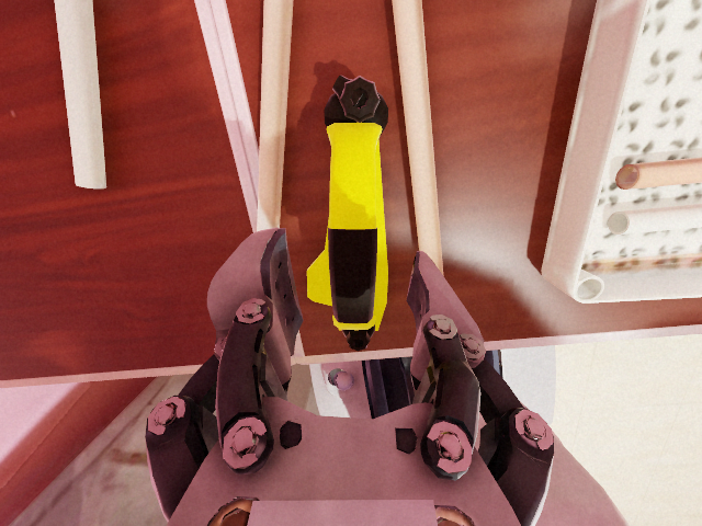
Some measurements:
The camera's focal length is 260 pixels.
Does the copper-orange pipe at <686, 171> appear on the left or right relative to the tool tip?
It's right for the copper-orange pipe at <686, 171>.
I need to line up with the spot at pixel <681, 123>. How far sideways in cm?
19.8 cm to the right, more or less.
the depth at the copper-orange pipe at <686, 171> in cm?
15.6 cm or so.
